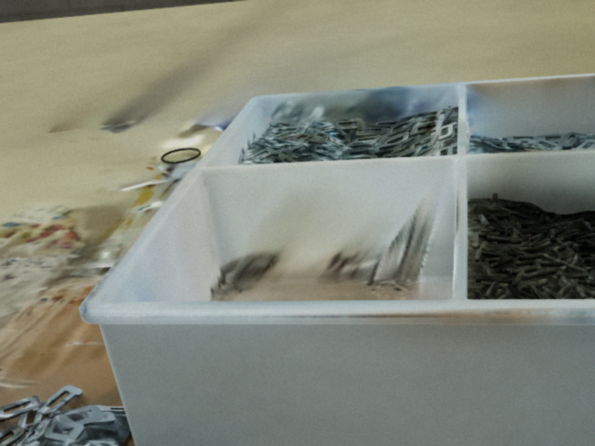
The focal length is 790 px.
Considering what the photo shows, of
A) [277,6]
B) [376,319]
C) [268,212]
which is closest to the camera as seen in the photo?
[376,319]

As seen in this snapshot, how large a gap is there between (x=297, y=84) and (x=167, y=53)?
17.6cm

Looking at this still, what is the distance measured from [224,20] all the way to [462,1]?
8.48 inches

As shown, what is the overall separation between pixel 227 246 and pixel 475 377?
111 millimetres

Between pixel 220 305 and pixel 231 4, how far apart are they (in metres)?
0.692

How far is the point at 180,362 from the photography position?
0.174m

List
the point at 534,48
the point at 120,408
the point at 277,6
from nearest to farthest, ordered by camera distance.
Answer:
the point at 120,408, the point at 534,48, the point at 277,6

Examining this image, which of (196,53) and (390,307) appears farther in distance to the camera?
(196,53)

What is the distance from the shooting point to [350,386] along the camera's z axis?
6.63 inches

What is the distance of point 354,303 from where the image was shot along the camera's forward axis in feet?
0.522

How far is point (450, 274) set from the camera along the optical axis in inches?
9.49

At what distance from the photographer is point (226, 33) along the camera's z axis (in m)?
0.666

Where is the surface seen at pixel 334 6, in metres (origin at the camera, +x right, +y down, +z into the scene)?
(0.034, -0.201, 0.726)

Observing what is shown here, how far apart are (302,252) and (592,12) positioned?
417 millimetres

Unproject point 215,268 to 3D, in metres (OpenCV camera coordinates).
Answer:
(-0.026, 0.014, 0.249)

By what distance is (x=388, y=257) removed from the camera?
243 mm

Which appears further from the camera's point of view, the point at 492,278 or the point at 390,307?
the point at 492,278

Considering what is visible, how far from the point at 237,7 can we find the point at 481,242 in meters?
0.630

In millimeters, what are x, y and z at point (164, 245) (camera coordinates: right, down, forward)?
(-36, 6, 210)

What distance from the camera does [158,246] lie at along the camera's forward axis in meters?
0.206

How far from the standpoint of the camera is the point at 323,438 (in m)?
0.176

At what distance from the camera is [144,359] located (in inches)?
6.92

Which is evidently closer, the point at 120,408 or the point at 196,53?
the point at 120,408
